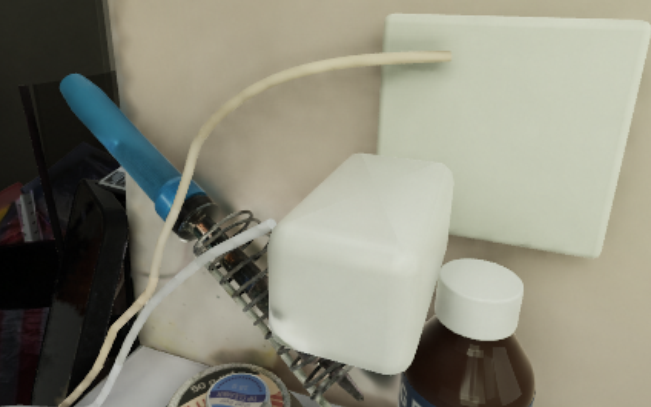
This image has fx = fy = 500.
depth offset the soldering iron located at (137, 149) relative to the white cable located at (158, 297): 2.1 inches.
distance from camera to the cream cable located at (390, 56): 6.6 inches.
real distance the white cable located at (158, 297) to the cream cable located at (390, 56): 4.6 inches.
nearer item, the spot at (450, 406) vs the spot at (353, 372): The spot at (450, 406).
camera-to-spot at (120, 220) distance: 10.6 inches.
